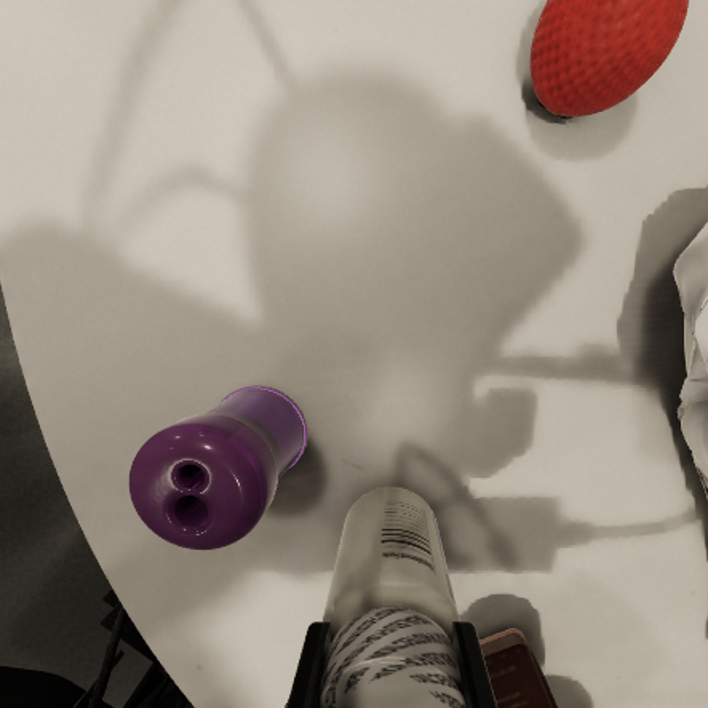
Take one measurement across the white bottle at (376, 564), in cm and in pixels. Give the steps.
True span: about 4.1 cm
Edge pixels: (335, 564), (447, 566)
Span in the image = sqrt((447 - 335)^2 + (566 - 564)^2) = 112 px
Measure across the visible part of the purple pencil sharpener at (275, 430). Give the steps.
True span: about 4.5 cm
Edge pixels: (232, 391), (301, 455)
Span in the image = sqrt((301 - 232)^2 + (455 - 391)^2) = 94 px
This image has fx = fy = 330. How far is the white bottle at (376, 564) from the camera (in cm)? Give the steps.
Distance from the camera = focal length * true span / span in the image = 330 * 4.1 / 112 = 12.1 cm
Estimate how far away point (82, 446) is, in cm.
16.6
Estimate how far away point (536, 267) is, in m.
0.149
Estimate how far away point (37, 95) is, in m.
0.137
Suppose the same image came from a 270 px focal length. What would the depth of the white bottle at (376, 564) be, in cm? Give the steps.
Distance from the camera = focal length * true span / span in the image = 270 * 4.1 / 112 = 9.9 cm
